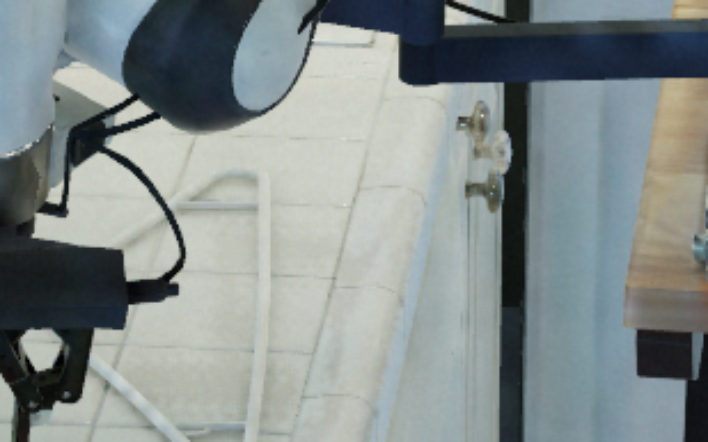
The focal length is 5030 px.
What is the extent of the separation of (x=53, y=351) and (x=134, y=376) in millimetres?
59

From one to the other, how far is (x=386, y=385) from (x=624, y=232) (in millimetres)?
1411

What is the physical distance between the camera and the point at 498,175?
3.775 metres

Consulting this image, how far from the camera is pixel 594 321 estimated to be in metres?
4.312

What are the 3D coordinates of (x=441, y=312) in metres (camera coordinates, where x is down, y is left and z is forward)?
(0.058, -0.056, 3.212)

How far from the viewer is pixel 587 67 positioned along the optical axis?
2663 mm

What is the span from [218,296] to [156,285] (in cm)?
41.5

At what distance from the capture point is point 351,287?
9.791ft

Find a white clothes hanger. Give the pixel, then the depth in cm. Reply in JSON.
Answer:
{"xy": [193, 188], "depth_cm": 311.2}

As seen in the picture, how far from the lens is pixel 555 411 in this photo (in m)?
4.347

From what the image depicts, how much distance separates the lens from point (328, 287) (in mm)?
2986

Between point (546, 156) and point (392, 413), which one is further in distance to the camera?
point (546, 156)

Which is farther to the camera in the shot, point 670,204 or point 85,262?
point 670,204

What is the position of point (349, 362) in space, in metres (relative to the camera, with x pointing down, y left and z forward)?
(0.081, 0.003, 2.878)

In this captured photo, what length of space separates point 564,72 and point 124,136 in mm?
605

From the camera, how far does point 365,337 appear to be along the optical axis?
291.2 centimetres

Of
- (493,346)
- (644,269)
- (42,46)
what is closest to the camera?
(42,46)

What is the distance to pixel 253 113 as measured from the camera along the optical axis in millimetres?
2550
